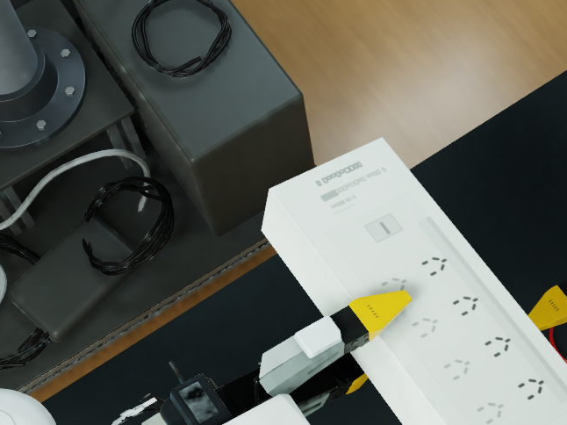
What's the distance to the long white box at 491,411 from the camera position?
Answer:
about 92 centimeters
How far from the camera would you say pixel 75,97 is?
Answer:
about 207 centimeters
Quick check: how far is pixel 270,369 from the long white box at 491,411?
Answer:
about 16 centimeters
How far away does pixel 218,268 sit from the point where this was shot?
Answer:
about 213 centimeters
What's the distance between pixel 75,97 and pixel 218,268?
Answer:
about 36 centimeters
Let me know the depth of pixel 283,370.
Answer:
about 90 centimeters
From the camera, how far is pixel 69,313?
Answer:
about 207 centimeters
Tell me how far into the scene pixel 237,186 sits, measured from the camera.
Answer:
about 203 centimeters
